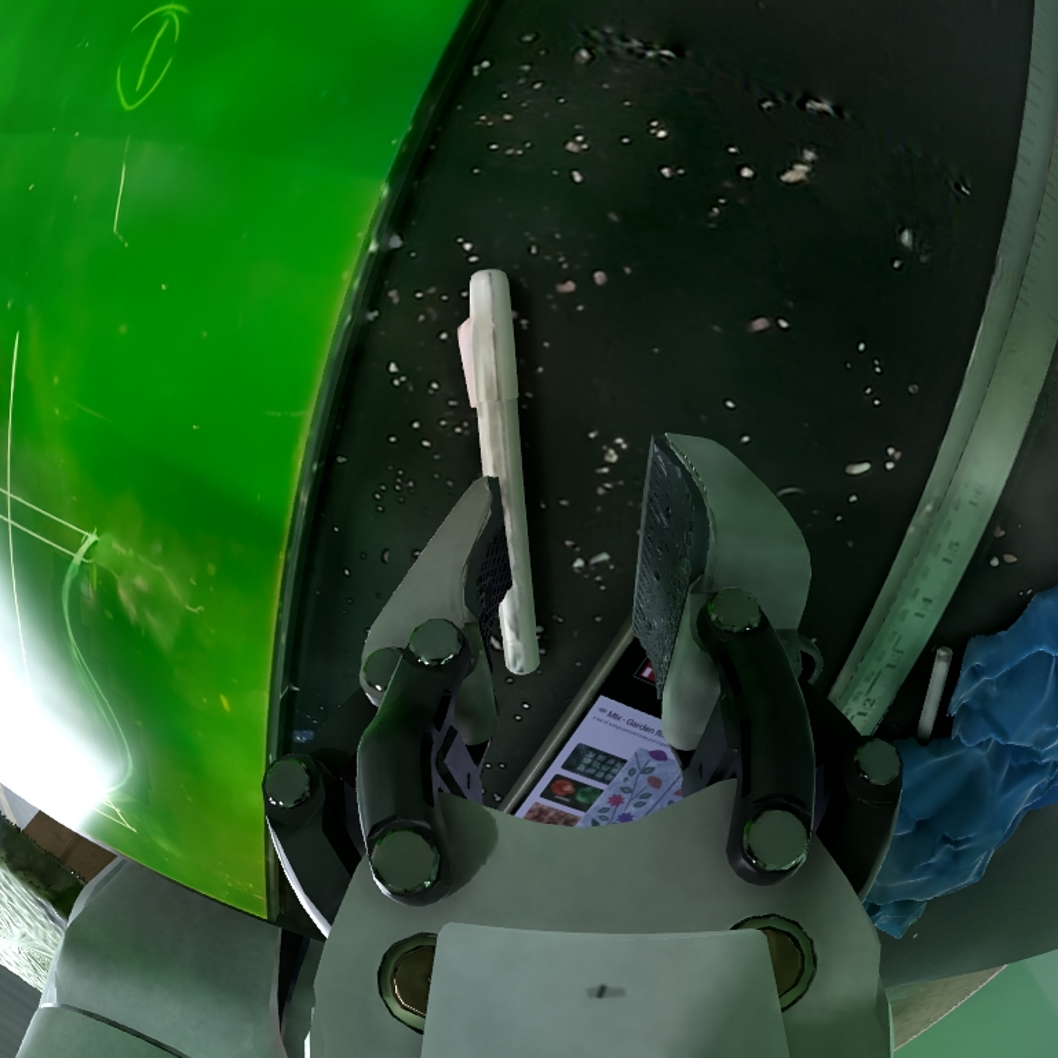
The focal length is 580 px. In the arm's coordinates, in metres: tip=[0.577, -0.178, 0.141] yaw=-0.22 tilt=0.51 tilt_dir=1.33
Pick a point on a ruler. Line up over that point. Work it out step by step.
Ruler: at (973, 488)
Spot straight below the gripper: (567, 439)
Offset right in the image ~ 0.155 m
Offset up in the image ~ -0.018 m
Image right, in the arm's axes = (cos(yaw), sin(yaw)) = (cos(-0.22), sin(-0.22)) = (0.976, -0.218)
Image up, in the arm's axes = (-sin(yaw), cos(yaw)) = (0.218, 0.976)
Move = offset right * image right + offset up * image up = 0.155 * (0.976, -0.218) + (-0.018) * (0.218, 0.976) = (0.147, -0.051) m
Target = tip + move = (0.577, -0.178) + (0.147, -0.051) = (0.724, -0.229) m
Length of the move = sqrt(0.147**2 + (-0.051)**2) = 0.156 m
Already lined up (within 0.02 m)? 0.156 >= 0.02, so no
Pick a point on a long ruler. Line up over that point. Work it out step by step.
Long ruler: at (971, 397)
Spot straight below the gripper: (567, 439)
Offset right in the image ~ 0.150 m
Offset up in the image ~ 0.017 m
Image right, in the arm's axes = (cos(yaw), sin(yaw)) = (cos(-0.22), sin(-0.22)) = (0.976, -0.218)
Image up, in the arm's axes = (-sin(yaw), cos(yaw)) = (0.218, 0.976)
Move = offset right * image right + offset up * image up = 0.150 * (0.976, -0.218) + 0.017 * (0.218, 0.976) = (0.150, -0.016) m
Target = tip + move = (0.577, -0.178) + (0.150, -0.016) = (0.727, -0.194) m
Length of the move = sqrt(0.150**2 + (-0.016)**2) = 0.151 m
Already lined up (within 0.02 m)? 0.151 >= 0.02, so no
